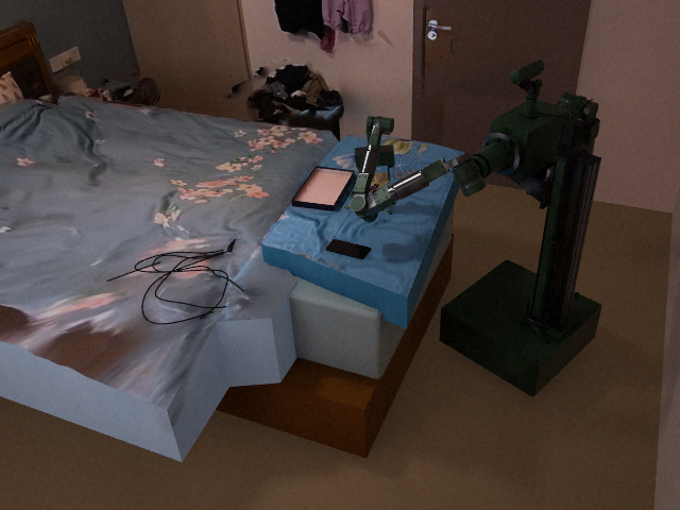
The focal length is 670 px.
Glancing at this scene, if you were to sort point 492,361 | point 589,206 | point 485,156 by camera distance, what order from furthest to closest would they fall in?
point 492,361 > point 589,206 > point 485,156

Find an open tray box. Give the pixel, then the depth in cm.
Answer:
(322, 193), 292.6 cm

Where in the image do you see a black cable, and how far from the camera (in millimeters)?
(232, 243), 2737 millimeters

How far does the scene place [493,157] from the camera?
94.12 inches

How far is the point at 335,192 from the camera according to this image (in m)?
2.928

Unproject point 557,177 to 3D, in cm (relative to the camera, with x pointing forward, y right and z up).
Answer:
(246.5, 79.8, 28.3)

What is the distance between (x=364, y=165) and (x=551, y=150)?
73.7 cm

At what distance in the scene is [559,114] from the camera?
2510 millimetres

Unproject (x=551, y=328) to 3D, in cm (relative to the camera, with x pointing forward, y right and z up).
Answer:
(285.4, 90.1, -31.4)

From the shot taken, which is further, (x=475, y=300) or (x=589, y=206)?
(x=475, y=300)

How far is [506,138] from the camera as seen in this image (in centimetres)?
242.6

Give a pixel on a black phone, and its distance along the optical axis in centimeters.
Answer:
(343, 247), 258.5 centimeters

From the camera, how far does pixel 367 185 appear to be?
2447mm

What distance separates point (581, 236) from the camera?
259.3cm

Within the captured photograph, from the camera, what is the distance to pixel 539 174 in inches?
100.46

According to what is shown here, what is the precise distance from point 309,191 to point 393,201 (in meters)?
0.610

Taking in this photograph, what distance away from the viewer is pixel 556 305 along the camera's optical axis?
278.6cm

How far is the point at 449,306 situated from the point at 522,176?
2.506ft

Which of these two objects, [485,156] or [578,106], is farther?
[578,106]

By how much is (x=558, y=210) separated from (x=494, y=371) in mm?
792
